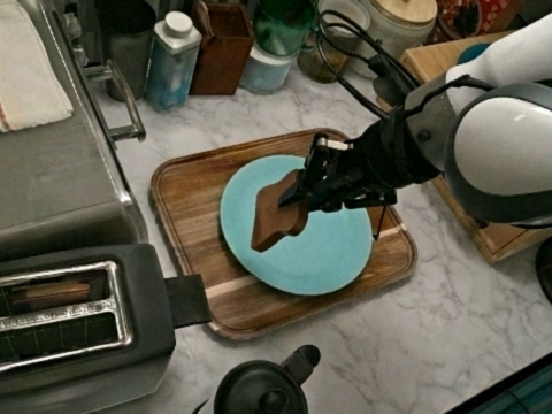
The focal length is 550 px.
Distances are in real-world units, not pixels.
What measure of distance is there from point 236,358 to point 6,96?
0.45m

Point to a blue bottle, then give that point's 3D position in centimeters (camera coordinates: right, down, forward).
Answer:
(170,67), at (-16.7, -22.1, 87.3)

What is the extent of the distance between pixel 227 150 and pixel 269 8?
284mm

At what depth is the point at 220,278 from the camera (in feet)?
2.66

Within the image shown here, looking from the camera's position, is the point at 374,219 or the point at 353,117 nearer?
the point at 374,219

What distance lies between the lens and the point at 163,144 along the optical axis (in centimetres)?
92.7

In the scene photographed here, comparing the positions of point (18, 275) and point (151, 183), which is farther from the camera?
point (151, 183)

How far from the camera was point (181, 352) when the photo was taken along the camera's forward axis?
757mm

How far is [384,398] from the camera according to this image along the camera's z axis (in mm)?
807

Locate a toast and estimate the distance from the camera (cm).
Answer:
[268,221], 68.8 cm

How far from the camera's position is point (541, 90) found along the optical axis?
1.229 feet

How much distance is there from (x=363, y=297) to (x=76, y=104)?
51.6 centimetres

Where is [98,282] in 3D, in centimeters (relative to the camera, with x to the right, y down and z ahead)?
(-20.5, 8.7, 63.6)

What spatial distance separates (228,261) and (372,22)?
21.62 inches

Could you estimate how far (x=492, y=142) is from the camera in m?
0.36

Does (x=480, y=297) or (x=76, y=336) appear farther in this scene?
(x=480, y=297)

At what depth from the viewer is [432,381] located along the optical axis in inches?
33.21

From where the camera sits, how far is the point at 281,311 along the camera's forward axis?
0.81 m

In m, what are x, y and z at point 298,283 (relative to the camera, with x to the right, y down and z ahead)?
(0.034, 0.115, 0.832)
